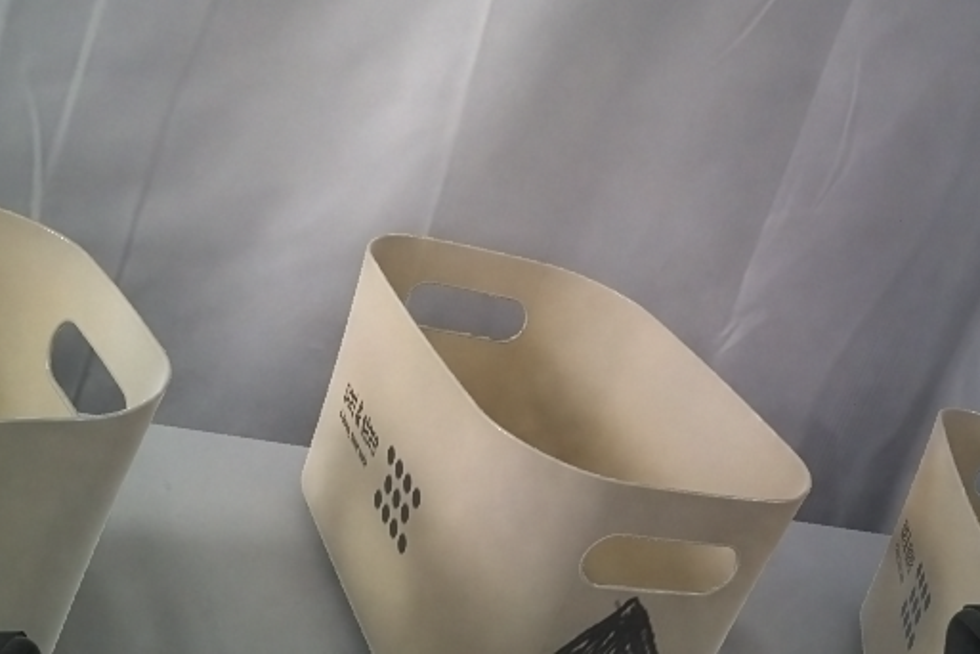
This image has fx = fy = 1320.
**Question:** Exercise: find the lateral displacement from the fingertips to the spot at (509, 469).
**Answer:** 0.3 centimeters to the right

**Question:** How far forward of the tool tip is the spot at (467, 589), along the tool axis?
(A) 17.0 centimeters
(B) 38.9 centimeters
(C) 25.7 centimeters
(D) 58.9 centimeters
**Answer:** B

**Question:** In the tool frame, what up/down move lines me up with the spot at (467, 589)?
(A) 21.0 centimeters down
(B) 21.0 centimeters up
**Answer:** A

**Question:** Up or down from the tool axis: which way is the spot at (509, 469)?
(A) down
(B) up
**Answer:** A

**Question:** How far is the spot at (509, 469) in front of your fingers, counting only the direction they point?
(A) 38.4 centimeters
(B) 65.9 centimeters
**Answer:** A

